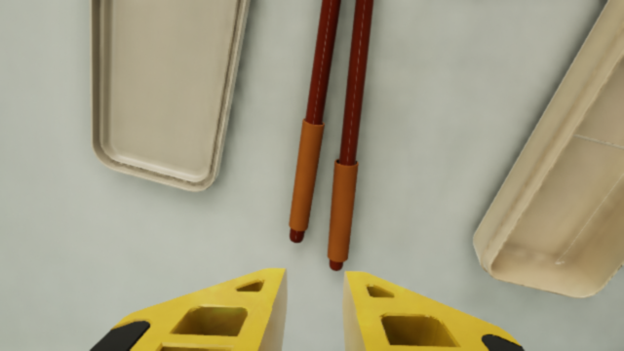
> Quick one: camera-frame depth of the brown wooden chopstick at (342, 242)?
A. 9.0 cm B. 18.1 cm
B
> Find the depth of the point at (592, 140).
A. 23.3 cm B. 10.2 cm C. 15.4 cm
C
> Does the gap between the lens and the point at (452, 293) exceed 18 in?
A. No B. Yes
A
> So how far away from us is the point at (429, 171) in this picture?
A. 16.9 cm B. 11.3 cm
A
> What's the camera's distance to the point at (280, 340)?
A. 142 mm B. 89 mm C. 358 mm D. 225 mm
B
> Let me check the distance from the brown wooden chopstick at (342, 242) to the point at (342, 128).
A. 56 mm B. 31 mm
A
